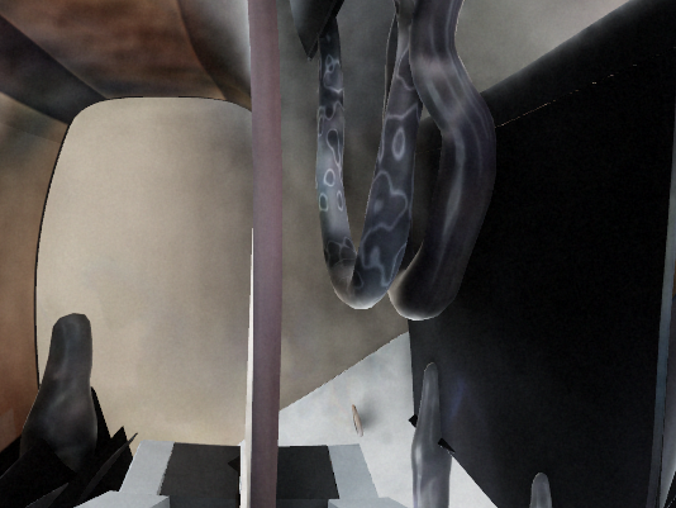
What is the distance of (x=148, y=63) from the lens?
187 millimetres

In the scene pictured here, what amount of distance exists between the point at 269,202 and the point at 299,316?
0.27 metres

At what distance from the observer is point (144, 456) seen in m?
0.07

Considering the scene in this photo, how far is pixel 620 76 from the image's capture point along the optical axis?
0.11 metres

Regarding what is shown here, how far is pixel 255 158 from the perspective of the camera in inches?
1.94

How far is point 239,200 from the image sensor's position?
1.018 feet

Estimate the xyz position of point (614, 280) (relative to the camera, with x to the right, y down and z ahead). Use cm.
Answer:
(6.2, 0.8, 11.8)

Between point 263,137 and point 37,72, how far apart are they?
182mm

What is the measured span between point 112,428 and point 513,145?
27.0cm

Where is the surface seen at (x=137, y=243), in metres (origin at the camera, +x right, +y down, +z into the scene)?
(-0.111, -0.004, 0.304)

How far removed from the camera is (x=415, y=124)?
163 millimetres

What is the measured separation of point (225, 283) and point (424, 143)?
0.13 metres

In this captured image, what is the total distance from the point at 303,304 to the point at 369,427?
0.276ft

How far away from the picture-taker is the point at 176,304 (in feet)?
1.01

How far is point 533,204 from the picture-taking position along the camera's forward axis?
0.15 metres

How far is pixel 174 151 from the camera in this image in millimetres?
303

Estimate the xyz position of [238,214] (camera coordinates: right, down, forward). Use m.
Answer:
(-0.055, -0.021, 0.311)
